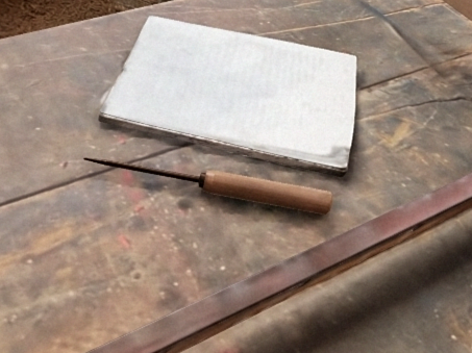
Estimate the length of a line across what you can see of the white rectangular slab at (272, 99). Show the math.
Actual span ≈ 23.3 cm
Opposite edges: (124, 65), (354, 118)
Apparent span = √((354 − 124)² + (118 − 65)²) = 236 px
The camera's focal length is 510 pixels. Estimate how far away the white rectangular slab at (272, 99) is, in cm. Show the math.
Distance from the camera = focal length × actual span / apparent span = 510 × 23.3 / 236 = 50.4 cm
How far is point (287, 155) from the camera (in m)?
0.456
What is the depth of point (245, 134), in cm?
46.8
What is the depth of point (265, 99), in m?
0.499
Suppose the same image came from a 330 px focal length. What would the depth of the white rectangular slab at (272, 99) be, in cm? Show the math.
Distance from the camera = focal length × actual span / apparent span = 330 × 23.3 / 236 = 32.6 cm
